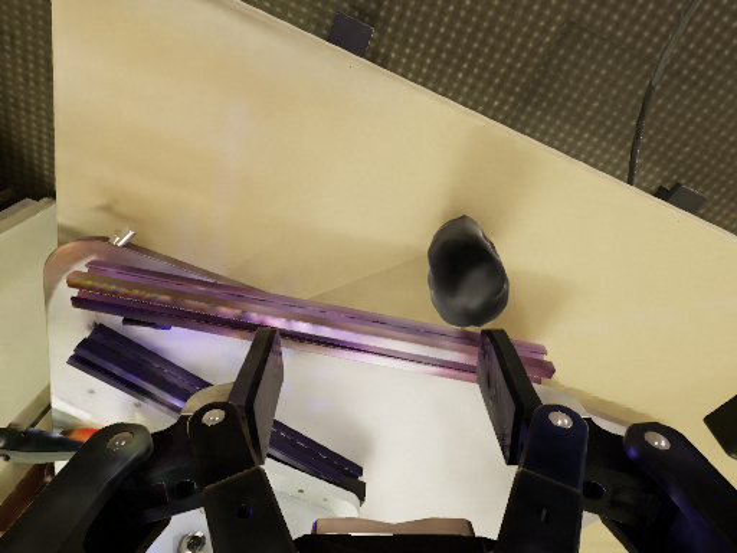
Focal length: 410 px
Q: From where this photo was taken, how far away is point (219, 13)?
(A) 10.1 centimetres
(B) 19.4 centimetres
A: B
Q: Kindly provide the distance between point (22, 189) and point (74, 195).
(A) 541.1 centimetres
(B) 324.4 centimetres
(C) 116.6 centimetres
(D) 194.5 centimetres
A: C
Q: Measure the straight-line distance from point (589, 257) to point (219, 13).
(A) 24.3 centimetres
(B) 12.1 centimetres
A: A
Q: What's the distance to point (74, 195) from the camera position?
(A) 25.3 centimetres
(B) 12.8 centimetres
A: A
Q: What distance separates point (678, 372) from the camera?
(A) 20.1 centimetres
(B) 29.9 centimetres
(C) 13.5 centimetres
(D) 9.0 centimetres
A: B
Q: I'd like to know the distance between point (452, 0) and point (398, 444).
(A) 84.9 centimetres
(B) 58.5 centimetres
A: A
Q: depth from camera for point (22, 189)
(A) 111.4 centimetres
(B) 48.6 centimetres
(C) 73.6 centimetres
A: A
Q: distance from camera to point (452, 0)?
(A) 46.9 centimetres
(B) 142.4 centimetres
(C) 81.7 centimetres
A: C
